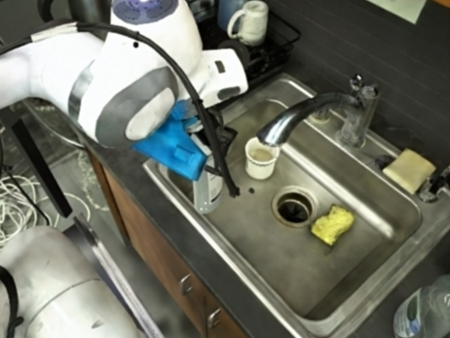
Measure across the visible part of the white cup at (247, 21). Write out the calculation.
Actual size ≈ 10.0 cm
Endpoints: (230, 19), (266, 24)
Apparent size = sqrt((266 - 230)^2 + (24 - 19)^2) = 36 px
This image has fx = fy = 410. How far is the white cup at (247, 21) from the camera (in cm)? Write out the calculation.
Distance = focal length * actual size / apparent size = 410 * 10.0 / 36 = 113.9 cm
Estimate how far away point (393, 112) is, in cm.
101.0
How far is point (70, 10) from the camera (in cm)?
115.2
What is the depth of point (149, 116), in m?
0.444
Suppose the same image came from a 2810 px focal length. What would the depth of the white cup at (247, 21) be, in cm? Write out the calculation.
Distance = focal length * actual size / apparent size = 2810 * 10.0 / 36 = 780.6 cm
